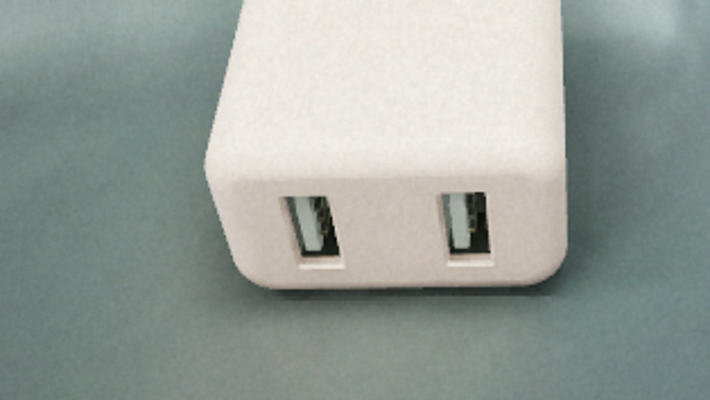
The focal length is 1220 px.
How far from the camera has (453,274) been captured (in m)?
0.15

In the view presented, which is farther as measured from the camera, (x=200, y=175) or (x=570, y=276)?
(x=200, y=175)

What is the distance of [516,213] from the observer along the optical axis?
5.45 inches

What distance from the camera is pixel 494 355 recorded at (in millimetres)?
147

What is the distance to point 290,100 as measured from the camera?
0.14m

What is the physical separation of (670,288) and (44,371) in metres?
0.08

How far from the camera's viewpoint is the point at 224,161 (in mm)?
138

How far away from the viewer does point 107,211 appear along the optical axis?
6.72 inches

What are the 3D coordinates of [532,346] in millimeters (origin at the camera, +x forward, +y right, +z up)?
(147, 21, -18)

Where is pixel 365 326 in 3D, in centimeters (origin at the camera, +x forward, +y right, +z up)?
(15.2, 0.1, -1.6)

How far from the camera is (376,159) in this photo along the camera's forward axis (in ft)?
0.44

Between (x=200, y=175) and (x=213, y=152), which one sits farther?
(x=200, y=175)

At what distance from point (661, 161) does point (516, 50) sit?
0.03 m

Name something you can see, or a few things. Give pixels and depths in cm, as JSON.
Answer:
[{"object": "white charger", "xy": [401, 179], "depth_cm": 13.6}]

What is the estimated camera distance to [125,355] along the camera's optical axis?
15.4 cm
